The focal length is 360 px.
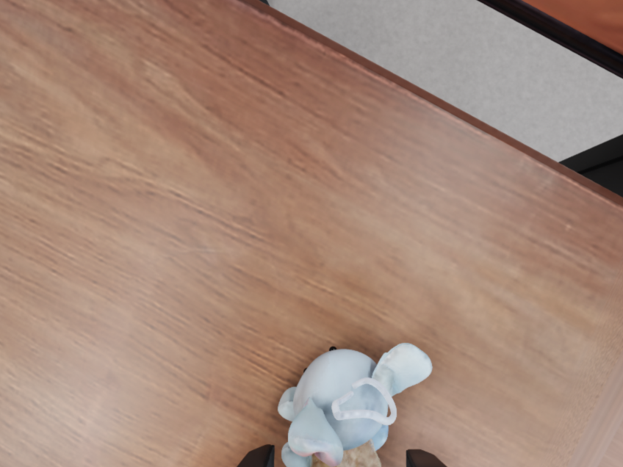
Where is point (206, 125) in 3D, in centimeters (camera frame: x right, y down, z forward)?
(-5.0, -5.1, 17.7)

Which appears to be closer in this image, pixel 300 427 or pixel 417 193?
pixel 300 427

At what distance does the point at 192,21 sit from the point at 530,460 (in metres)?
0.263

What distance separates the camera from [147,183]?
0.177 metres

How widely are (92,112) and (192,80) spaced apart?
0.051m

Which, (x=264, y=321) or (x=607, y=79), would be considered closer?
(x=264, y=321)

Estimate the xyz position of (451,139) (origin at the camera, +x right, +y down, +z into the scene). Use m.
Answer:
(0.067, -0.045, 0.167)

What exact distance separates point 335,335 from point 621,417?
139 millimetres

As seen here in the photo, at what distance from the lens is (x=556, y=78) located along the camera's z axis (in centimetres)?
78.2

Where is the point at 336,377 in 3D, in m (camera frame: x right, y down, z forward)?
(0.010, 0.054, 0.130)

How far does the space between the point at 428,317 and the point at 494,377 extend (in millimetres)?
42

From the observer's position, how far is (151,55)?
0.182m

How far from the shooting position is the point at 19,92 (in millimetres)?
186

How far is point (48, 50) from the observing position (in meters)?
0.186

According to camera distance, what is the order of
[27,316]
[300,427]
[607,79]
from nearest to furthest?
[300,427] < [27,316] < [607,79]

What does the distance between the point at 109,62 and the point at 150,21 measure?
0.028 m

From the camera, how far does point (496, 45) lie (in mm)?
798

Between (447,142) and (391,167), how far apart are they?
0.029 metres

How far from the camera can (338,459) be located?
111 millimetres

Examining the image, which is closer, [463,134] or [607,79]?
[463,134]

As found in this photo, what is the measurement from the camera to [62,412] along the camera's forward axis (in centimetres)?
17.3

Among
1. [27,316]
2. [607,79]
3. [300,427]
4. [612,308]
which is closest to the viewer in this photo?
[300,427]

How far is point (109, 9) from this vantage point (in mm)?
185
